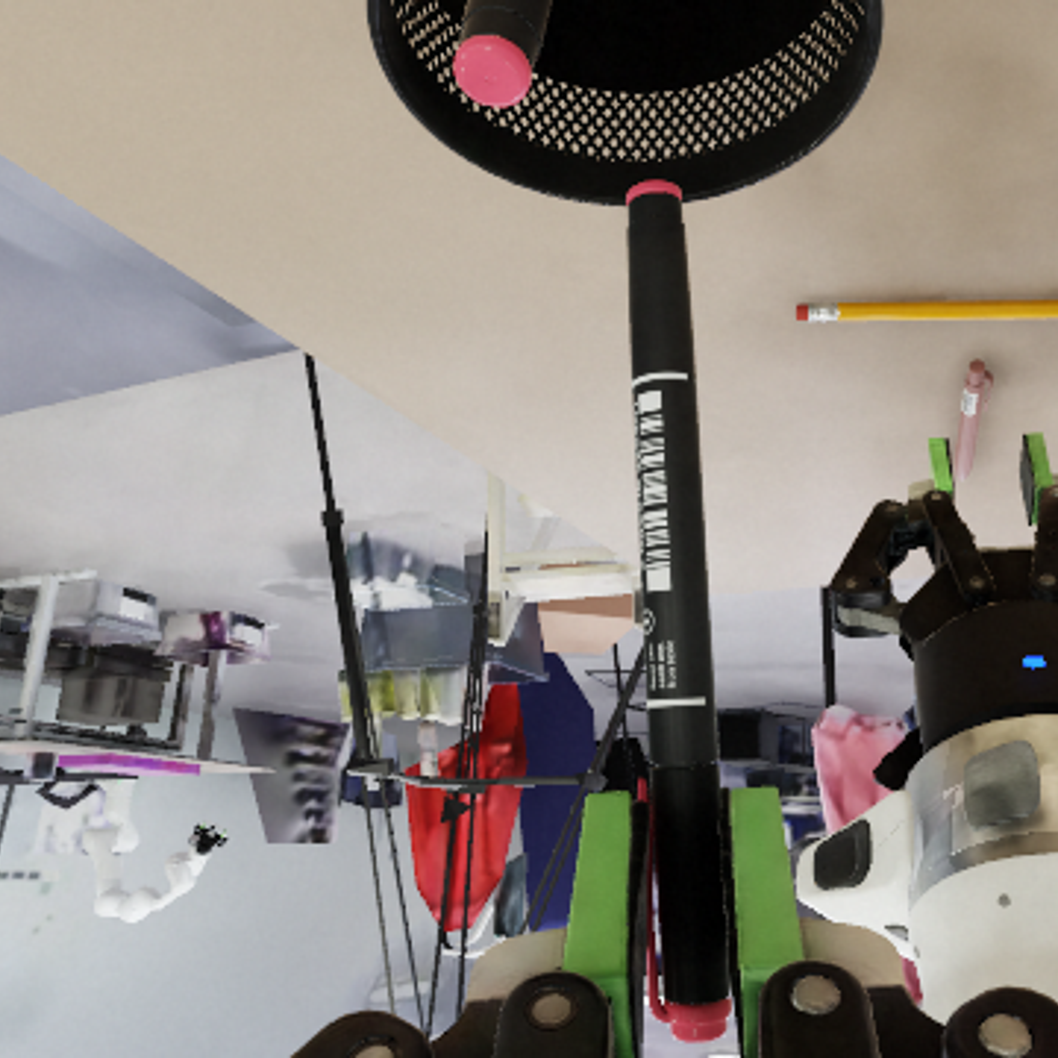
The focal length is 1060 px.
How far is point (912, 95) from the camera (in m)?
0.321
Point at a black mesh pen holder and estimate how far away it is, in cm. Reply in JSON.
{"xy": [733, 39], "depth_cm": 21.7}
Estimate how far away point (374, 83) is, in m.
0.320
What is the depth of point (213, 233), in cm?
39.8
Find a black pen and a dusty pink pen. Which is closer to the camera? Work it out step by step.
Black pen: pixel (674, 462), depth ≈ 16.6 cm
Dusty pink pen: pixel (971, 386), depth ≈ 48.8 cm
Compare the depths: 16.6 < 48.8
Closer: black pen
